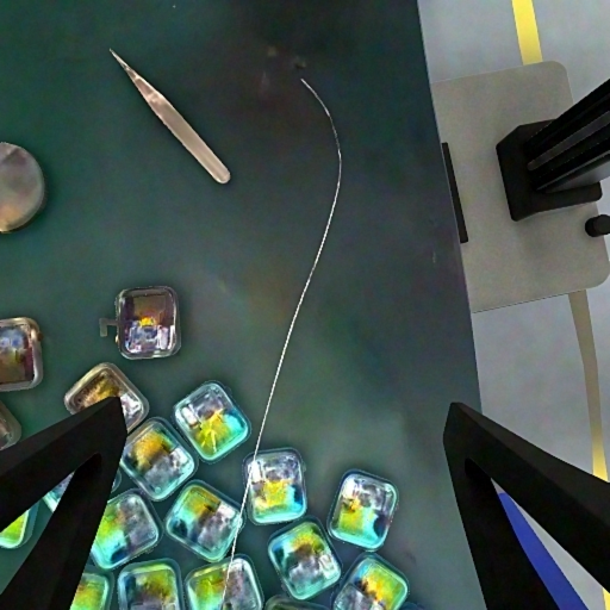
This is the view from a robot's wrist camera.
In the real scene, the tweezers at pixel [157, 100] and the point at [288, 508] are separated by 10.6 inches, point to point.
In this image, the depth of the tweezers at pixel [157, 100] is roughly 10.4 inches.
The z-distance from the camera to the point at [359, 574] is 10.2 inches.
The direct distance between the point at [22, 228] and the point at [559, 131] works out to 28.7 inches.
